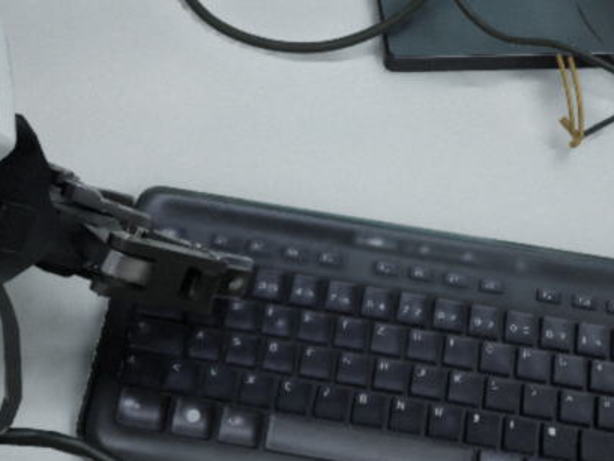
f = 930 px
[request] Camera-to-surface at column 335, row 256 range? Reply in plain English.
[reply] Its depth is about 49.6 cm.
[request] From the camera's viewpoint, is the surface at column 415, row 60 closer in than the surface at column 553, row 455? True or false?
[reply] false
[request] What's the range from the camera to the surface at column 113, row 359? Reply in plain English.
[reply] About 46.8 cm.
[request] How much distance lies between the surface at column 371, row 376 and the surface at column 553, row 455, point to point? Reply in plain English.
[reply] They're about 9.7 cm apart.
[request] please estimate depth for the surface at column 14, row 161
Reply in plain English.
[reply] That's 36.0 cm.
